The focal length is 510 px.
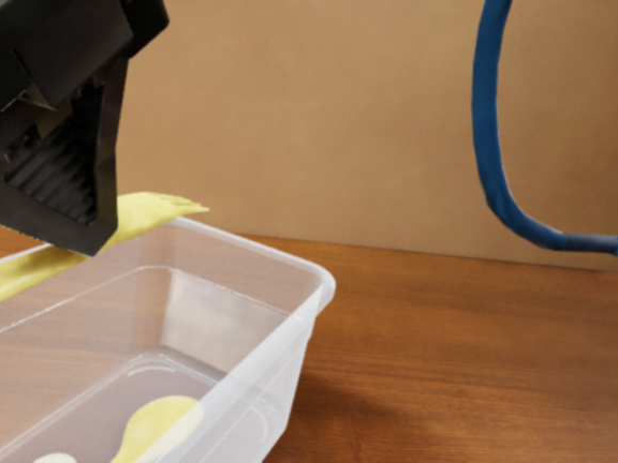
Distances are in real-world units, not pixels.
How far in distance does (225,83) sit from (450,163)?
260mm

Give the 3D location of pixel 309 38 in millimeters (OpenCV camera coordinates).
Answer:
(1, -189, 500)

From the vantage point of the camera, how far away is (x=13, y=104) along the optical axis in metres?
0.112

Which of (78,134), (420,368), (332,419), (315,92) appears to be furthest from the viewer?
(315,92)

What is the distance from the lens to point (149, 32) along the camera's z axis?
12.0 cm

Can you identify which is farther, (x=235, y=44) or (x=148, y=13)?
(x=235, y=44)

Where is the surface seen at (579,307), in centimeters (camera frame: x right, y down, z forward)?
(28.9, 8.1, 54.6)

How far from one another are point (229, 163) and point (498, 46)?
1.420ft

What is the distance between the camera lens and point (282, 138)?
536mm

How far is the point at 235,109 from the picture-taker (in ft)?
1.698

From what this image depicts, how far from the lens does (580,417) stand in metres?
0.365

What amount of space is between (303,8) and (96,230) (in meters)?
0.388

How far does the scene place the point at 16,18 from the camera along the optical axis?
8.4 centimetres

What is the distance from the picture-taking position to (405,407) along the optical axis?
341mm

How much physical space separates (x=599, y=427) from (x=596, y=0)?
1.377ft

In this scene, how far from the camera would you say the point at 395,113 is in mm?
542

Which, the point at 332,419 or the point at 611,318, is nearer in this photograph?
the point at 332,419

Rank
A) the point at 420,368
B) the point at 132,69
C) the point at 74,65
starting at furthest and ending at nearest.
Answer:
the point at 132,69 > the point at 420,368 > the point at 74,65

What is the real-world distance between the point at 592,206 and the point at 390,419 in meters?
0.446

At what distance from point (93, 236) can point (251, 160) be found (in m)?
0.378

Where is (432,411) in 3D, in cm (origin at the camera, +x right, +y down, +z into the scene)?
(8.3, 12.1, 34.3)

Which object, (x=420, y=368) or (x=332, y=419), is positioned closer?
(x=332, y=419)

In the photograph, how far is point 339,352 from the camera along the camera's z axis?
1.277 ft
